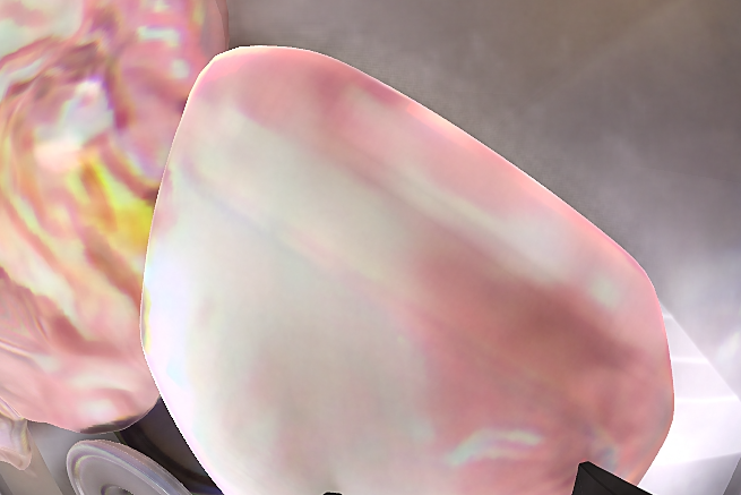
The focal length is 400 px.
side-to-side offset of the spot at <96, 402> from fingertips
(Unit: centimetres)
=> 14.0 centimetres to the left
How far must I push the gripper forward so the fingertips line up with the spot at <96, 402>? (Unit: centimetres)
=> 1.3 centimetres
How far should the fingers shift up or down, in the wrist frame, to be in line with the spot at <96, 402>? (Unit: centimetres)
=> 0.6 centimetres up
